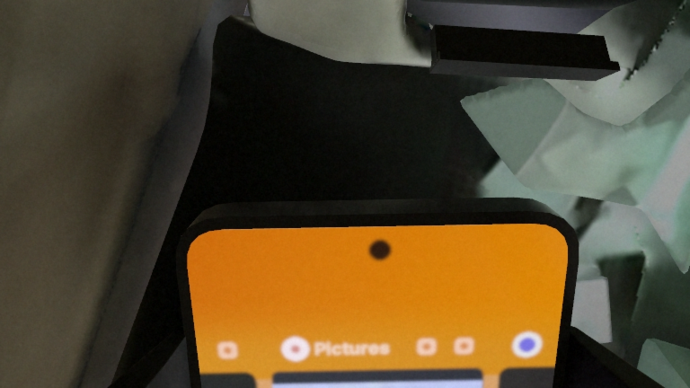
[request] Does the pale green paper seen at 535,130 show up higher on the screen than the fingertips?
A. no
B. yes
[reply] B.
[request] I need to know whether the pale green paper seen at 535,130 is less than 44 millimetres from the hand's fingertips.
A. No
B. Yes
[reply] A.
